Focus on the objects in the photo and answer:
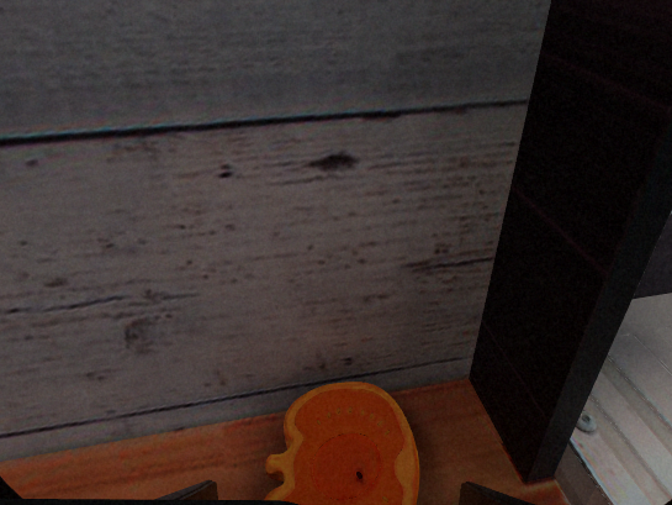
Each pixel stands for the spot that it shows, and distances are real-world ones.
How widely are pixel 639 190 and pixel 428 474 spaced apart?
0.397ft

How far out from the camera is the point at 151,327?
0.157 meters

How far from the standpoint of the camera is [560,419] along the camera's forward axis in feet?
0.503

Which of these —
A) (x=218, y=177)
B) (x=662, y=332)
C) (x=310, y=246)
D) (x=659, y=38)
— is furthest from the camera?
(x=662, y=332)

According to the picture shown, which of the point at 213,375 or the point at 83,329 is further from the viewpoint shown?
the point at 213,375

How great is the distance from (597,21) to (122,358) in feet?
0.544

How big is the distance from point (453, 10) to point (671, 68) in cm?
5.0

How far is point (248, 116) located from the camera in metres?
0.122

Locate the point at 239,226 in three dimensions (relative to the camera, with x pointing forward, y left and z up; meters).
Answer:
(0.141, 0.028, 0.008)

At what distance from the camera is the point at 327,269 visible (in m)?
0.158

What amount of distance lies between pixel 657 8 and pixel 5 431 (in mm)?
222

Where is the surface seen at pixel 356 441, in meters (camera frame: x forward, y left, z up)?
(0.159, -0.007, -0.060)

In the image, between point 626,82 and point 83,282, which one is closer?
point 626,82

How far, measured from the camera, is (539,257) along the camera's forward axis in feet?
0.471

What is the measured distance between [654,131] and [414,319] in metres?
0.103

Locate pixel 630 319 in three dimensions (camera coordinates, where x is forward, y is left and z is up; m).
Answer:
(0.208, -0.125, -0.028)

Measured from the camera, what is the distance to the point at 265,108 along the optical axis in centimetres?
12.2

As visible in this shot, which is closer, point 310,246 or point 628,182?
point 628,182

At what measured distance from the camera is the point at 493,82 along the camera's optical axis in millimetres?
131

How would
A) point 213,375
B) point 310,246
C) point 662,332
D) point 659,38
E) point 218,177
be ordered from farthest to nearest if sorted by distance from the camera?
point 662,332 → point 213,375 → point 310,246 → point 218,177 → point 659,38

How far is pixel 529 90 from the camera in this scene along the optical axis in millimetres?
134

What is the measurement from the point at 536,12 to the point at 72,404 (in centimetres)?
18.9

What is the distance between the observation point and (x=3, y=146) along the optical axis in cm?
11.4
